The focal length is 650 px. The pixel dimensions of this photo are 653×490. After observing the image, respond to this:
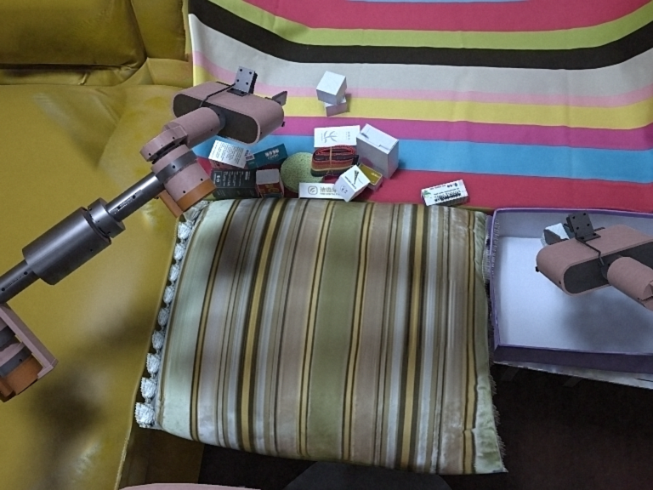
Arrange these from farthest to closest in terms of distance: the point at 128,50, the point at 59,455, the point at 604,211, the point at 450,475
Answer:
the point at 450,475, the point at 128,50, the point at 604,211, the point at 59,455

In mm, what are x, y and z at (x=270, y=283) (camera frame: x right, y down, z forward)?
(-86, 59, 994)

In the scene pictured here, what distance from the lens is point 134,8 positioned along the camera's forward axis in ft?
3.98

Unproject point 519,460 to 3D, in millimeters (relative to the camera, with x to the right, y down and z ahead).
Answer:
(427, 478, 1436)

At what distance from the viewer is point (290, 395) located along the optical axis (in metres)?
0.94

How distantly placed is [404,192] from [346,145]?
5.19 inches

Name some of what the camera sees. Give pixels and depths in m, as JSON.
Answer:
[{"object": "white medicine box", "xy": [232, 152], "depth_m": 1.156}, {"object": "white cube box", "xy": [331, 87], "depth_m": 1.166}, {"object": "brown striped cushion", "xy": [273, 276], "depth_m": 0.999}, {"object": "dental floss box", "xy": [325, 190], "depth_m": 1.131}]

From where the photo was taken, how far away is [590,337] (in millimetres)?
1104

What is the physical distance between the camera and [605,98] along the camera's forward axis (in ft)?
3.87

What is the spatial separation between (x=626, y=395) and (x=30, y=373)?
125.4 cm

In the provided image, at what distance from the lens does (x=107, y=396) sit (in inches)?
40.63

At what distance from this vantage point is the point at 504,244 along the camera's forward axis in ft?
3.90

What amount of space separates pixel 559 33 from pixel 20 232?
1056mm

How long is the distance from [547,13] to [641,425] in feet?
3.00

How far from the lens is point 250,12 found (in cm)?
123.9

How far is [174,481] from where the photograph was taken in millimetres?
1285

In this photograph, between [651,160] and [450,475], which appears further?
[450,475]

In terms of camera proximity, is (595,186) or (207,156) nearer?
(595,186)
